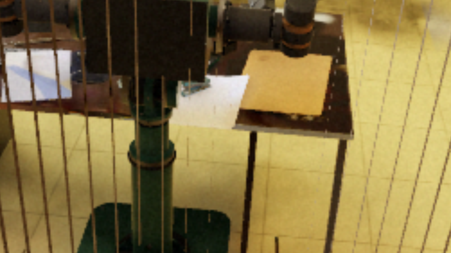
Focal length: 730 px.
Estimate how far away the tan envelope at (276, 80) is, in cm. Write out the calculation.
True size ≈ 27.2 cm
Opposite edges: (248, 78), (326, 86)
Size in the image = √((326 − 248)² + (86 − 78)²) = 78 px
Depth = focal length × true size / size in the image = 730 × 27.2 / 78 = 254.6 cm
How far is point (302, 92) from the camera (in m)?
2.47
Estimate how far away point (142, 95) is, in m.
2.04
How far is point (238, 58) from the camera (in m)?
2.64
